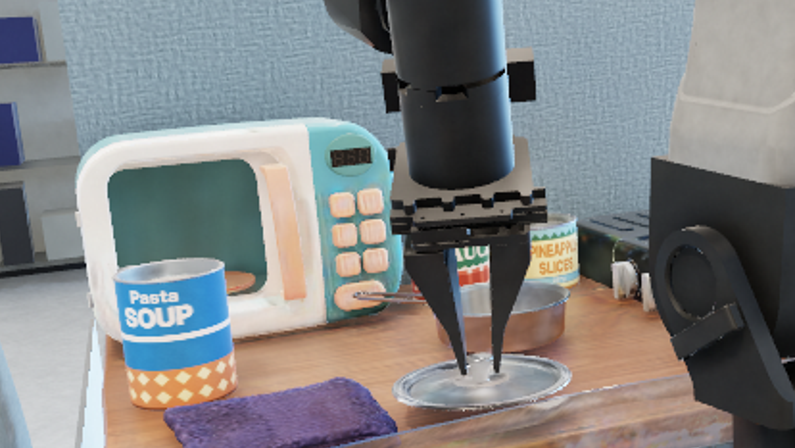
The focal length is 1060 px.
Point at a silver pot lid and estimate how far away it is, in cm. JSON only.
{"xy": [482, 381], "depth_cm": 57.8}
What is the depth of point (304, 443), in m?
0.536
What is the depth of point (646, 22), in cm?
98.4
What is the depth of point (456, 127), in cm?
53.0
